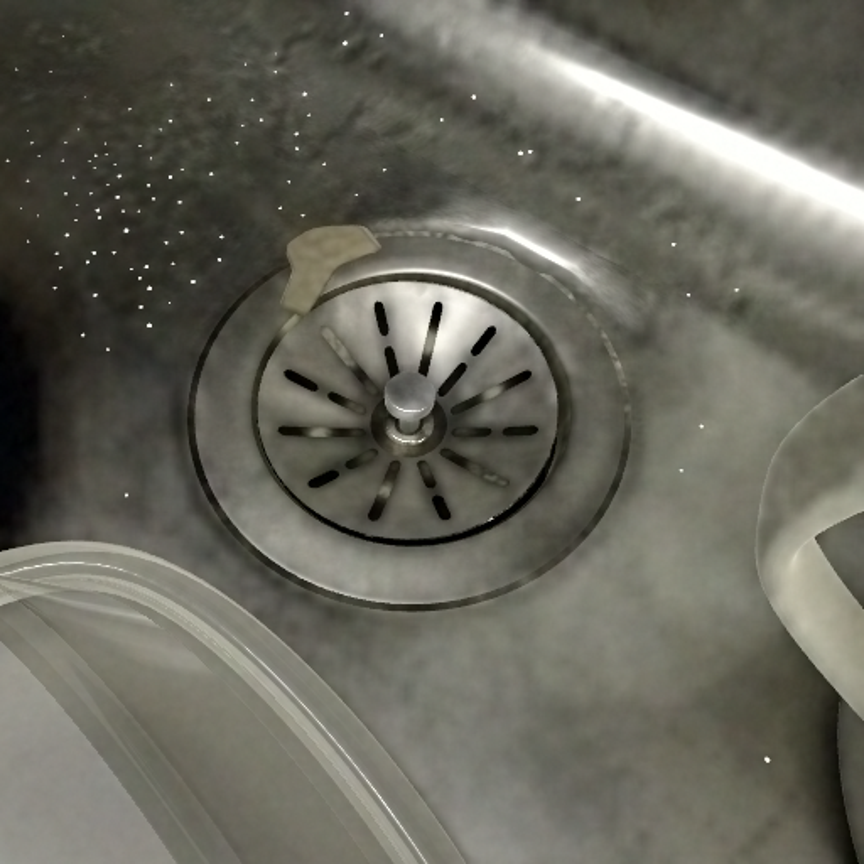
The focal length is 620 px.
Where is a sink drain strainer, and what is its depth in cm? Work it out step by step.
Pixel: (399, 451)
Endpoints: (256, 412), (558, 412)
Apparent span = 558 − 256 = 302 px
Actual span ≈ 8.2 cm
Depth = focal length × actual span ÷ apparent span = 620 × 8.2 ÷ 302 = 16.8 cm
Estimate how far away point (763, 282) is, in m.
0.178
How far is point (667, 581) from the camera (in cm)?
14.3
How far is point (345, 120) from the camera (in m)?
0.209
